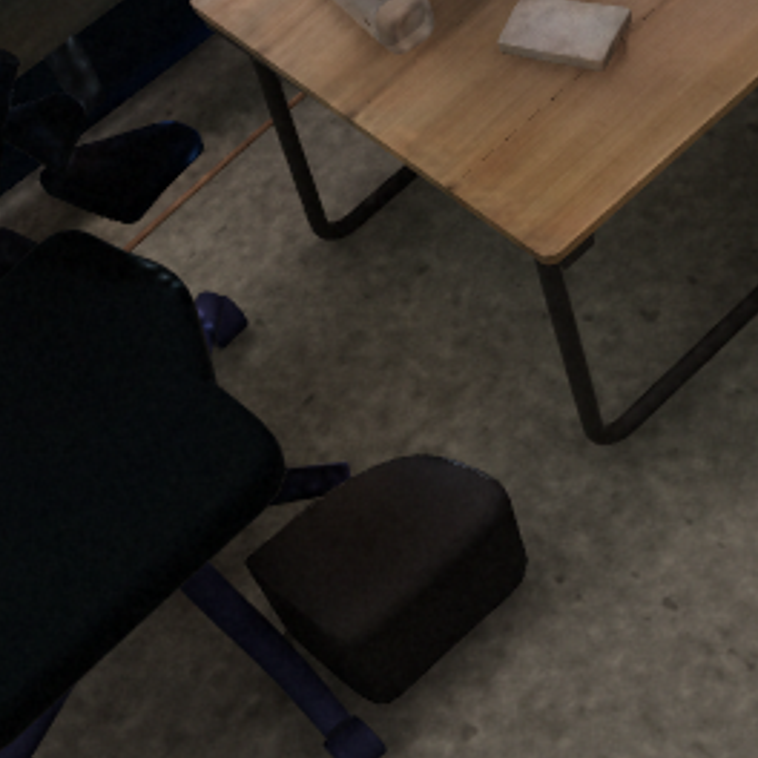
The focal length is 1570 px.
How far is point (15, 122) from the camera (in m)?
1.674
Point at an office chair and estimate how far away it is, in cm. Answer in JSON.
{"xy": [64, 363], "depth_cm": 159.6}
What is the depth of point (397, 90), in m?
1.612
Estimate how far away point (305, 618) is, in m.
1.649
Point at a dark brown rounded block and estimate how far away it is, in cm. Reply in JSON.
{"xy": [357, 575], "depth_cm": 164.6}
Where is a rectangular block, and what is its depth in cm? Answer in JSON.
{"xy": [587, 44], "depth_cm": 154.1}
